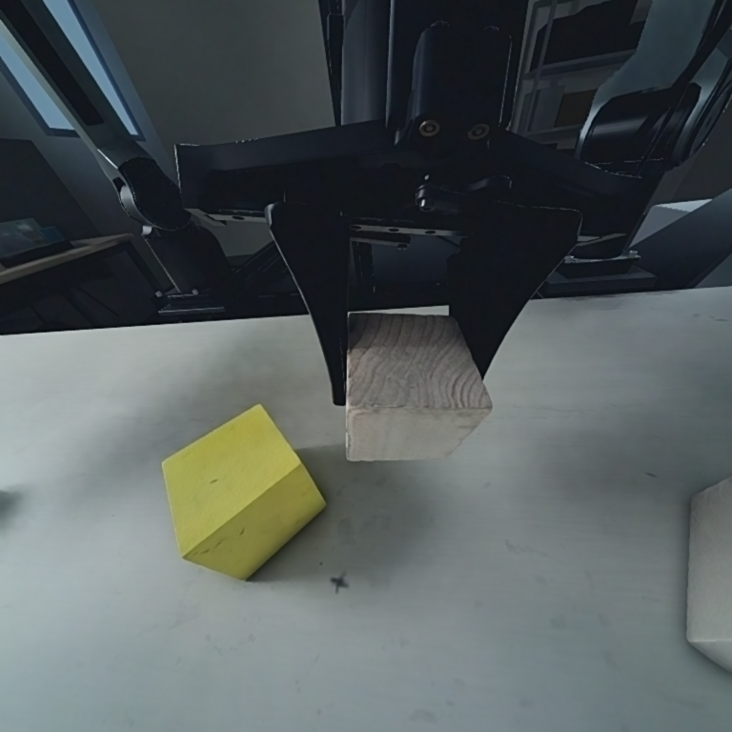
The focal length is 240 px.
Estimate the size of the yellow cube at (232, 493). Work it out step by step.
Real size ≈ 8.3 cm
Edge pixels: (199, 439), (270, 557)
Size in pixels = √((270 - 199)² + (557 - 439)²) = 138 px
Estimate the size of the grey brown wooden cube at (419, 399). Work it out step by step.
Real size ≈ 6.6 cm
Edge pixels: (419, 314), (419, 459)
Size in pixels = 459 - 314 = 145 px
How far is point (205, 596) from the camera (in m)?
0.137
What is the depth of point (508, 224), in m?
0.077
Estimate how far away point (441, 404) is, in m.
0.079
